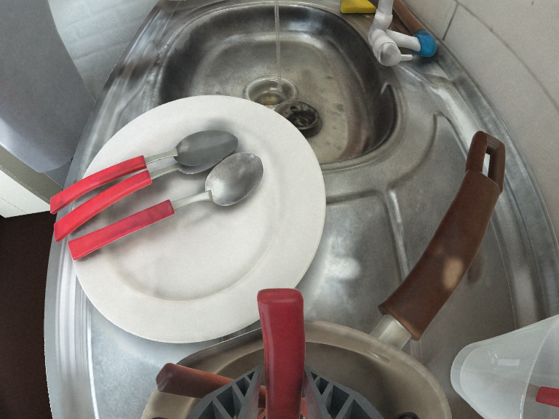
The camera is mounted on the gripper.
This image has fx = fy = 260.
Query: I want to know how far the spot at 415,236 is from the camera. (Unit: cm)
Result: 21.6 centimetres
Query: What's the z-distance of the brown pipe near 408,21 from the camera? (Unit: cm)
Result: 33.2 centimetres
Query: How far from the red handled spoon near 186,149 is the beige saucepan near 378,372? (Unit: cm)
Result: 25.5 centimetres
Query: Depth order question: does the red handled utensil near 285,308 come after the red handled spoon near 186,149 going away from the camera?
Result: No
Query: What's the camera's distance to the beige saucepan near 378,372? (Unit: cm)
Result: 16.0 centimetres
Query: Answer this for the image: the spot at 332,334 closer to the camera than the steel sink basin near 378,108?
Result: Yes
